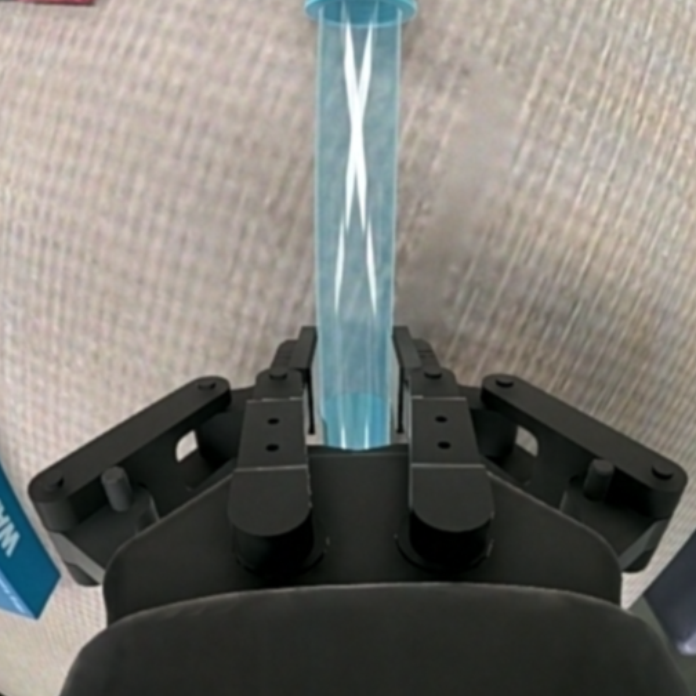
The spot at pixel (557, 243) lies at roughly 0.176 m from the camera.
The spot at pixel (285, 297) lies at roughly 0.186 m from the camera.
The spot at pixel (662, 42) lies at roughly 0.136 m from the camera.
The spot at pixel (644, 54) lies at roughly 0.139 m from the camera.
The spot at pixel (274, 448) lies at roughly 0.081 m from the camera.
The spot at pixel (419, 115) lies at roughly 0.157 m from the camera.
